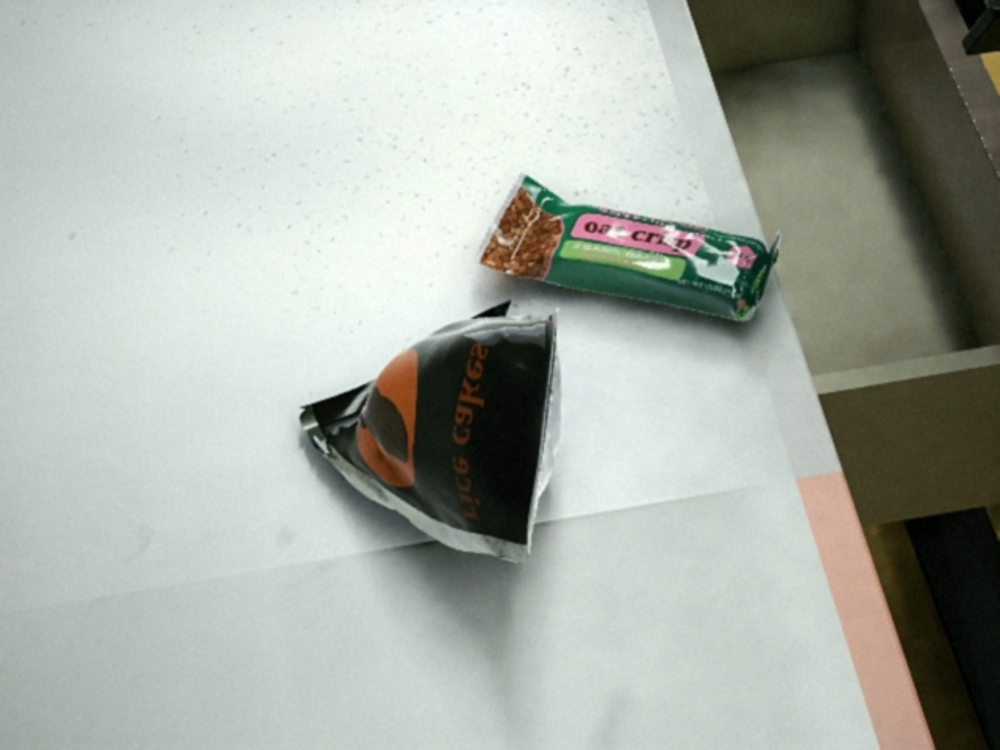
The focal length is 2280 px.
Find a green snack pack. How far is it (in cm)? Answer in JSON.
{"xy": [560, 257], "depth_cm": 100.9}
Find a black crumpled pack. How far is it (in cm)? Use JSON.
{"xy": [477, 414], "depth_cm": 88.7}
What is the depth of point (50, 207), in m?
1.099
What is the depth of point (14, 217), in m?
1.096
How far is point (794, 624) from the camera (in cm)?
88.3
